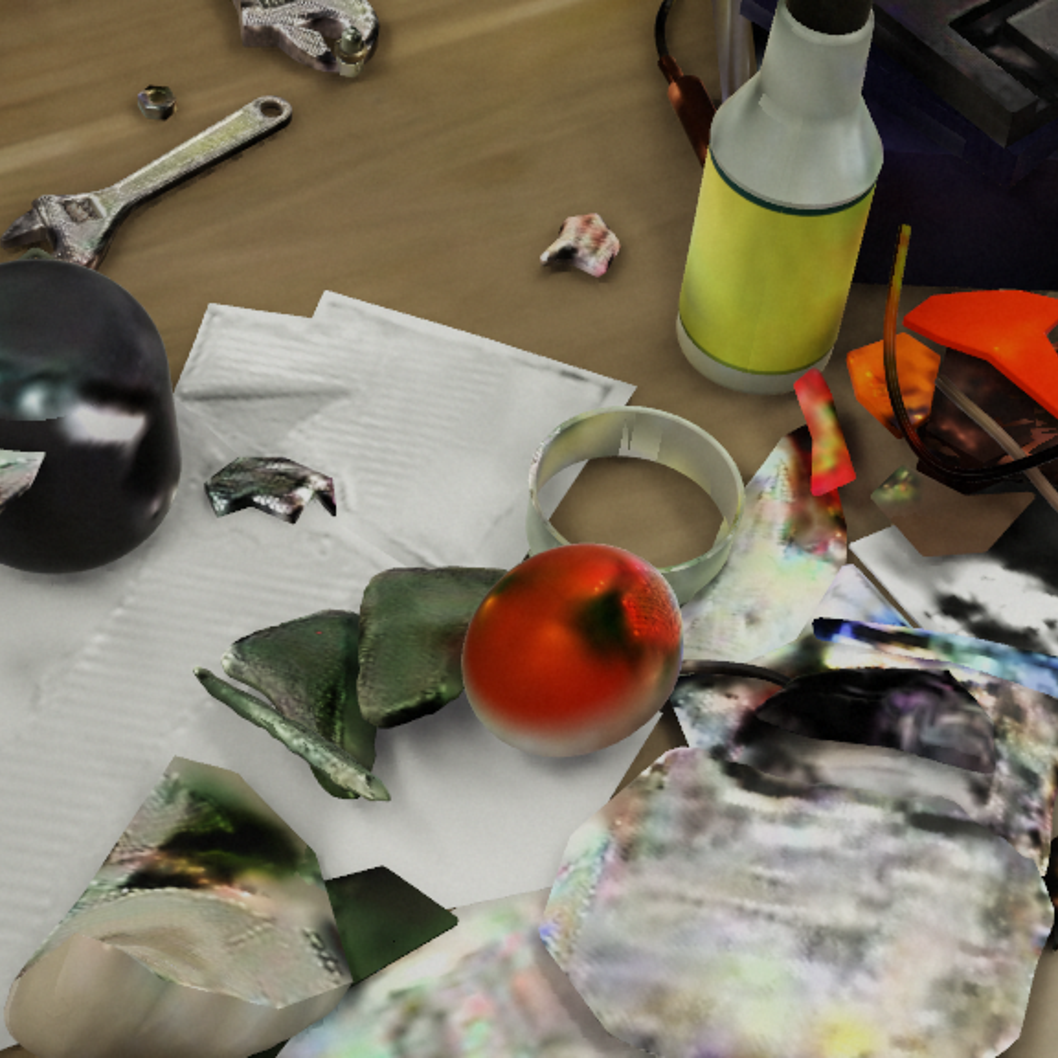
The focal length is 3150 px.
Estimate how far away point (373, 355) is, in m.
1.29
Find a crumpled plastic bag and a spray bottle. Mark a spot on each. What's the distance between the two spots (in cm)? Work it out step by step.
Crumpled plastic bag: pixel (774, 855), depth ≈ 115.5 cm
Spray bottle: pixel (798, 210), depth ≈ 123.0 cm
Difference in the image plane ≈ 24.4 cm
Depth difference = 123.0 - 115.5 = 7.5 cm
Total distance = sqrt(difference in the image plane^2 + depth difference^2) = sqrt(24.4^2 + 7.5^2) = 25.5 cm
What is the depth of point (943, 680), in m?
1.21
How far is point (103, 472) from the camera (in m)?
1.14
